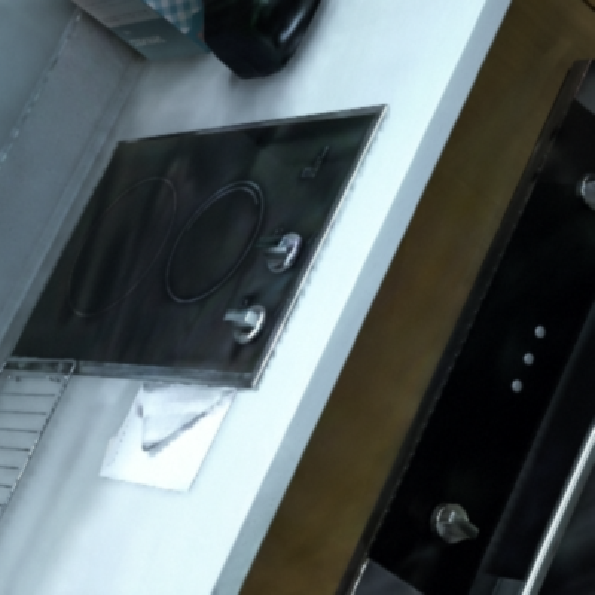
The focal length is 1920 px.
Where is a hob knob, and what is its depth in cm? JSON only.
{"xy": [252, 320], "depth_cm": 180.2}
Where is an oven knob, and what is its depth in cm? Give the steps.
Pixel: (452, 516)
Endpoints: (445, 502), (458, 542)
Span in pixels = sqrt((458 - 445)^2 + (542 - 502)^2) = 42 px
Physical span: about 4.0 cm
Distance from the camera = focal length * physical span / span in pixels = 1920 * 4.0 / 42 = 182.9 cm
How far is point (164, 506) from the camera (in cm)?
179.3
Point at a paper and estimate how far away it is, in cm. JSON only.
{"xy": [180, 449], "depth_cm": 181.8}
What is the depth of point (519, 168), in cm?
187.8
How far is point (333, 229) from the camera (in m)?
1.819
